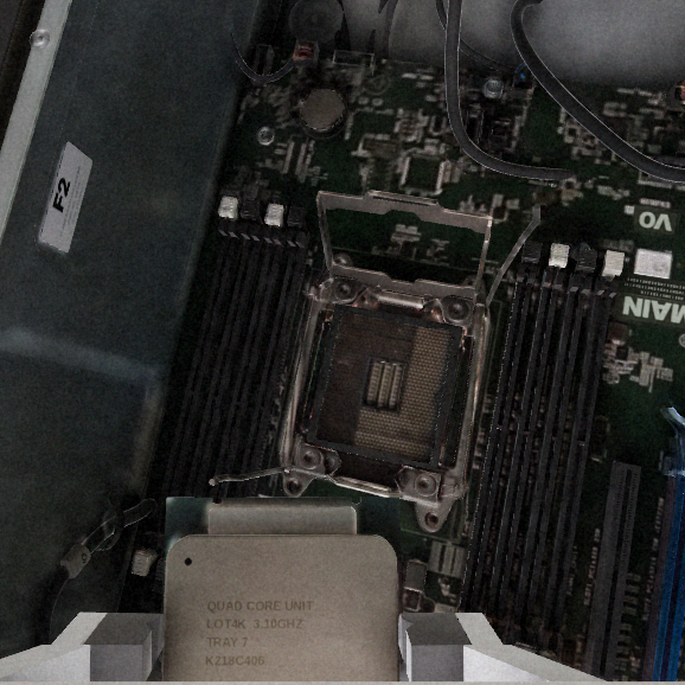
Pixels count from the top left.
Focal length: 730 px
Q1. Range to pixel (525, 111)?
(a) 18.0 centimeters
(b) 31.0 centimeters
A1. b

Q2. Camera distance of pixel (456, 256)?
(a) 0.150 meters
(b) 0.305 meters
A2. b

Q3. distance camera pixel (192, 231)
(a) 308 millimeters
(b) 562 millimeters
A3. a

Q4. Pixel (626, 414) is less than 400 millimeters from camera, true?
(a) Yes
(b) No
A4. a

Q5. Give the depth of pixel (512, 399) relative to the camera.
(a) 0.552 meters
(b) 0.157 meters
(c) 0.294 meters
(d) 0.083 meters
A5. c

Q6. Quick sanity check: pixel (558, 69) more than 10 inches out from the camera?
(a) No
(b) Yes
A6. b

